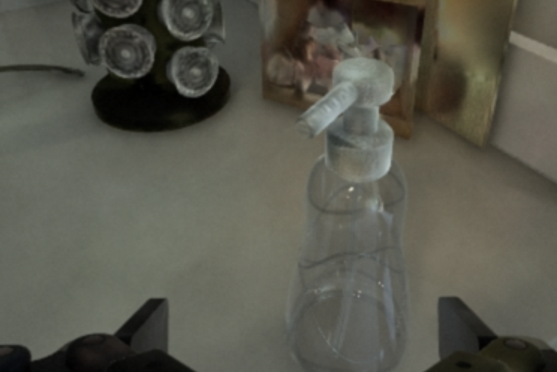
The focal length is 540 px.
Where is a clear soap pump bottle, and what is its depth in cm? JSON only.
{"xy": [345, 234], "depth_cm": 25.0}
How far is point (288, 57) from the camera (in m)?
0.563
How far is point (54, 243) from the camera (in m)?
0.402
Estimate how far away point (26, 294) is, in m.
0.362
